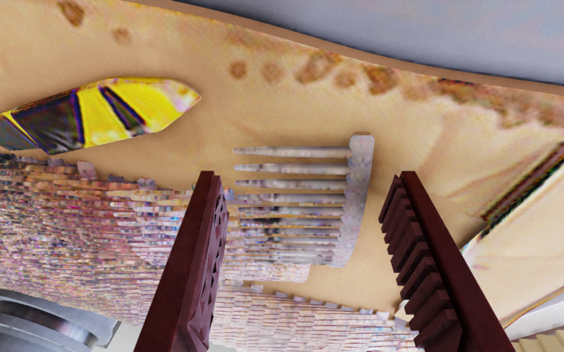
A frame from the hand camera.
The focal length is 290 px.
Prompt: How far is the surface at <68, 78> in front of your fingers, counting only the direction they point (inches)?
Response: 1.1 in more.

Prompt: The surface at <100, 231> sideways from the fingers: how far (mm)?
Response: Something like 97 mm to the left.

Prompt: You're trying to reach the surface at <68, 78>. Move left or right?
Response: Easy: left.

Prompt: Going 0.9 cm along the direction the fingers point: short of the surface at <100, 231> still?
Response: yes

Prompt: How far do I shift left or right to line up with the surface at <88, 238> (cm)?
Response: About 10.6 cm to the left.

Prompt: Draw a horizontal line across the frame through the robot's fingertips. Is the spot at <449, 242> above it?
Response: No.

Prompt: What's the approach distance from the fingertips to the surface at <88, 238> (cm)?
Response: 1.9 cm from the fingertips.

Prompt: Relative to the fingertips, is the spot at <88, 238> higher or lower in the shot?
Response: In the shot, the spot at <88, 238> appears lower than the fingertips.

